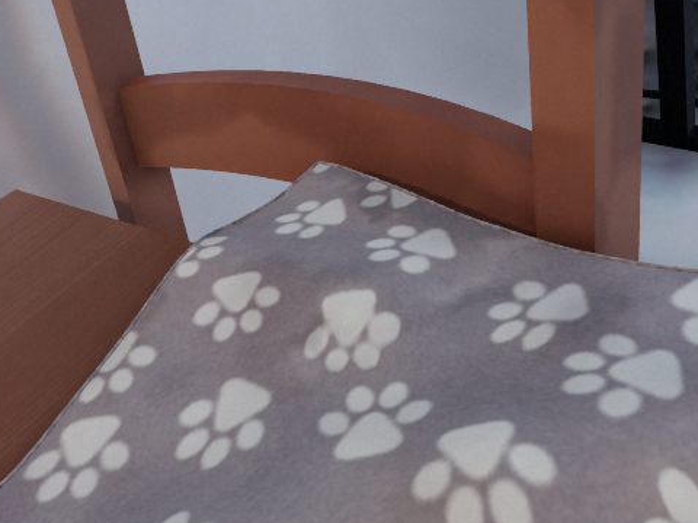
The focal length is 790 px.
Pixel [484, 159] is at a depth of 30.9 cm.
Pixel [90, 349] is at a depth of 30.0 cm.
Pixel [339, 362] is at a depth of 25.0 cm.
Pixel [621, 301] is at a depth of 23.6 cm.
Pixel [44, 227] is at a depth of 38.8 cm.
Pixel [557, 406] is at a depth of 20.2 cm.
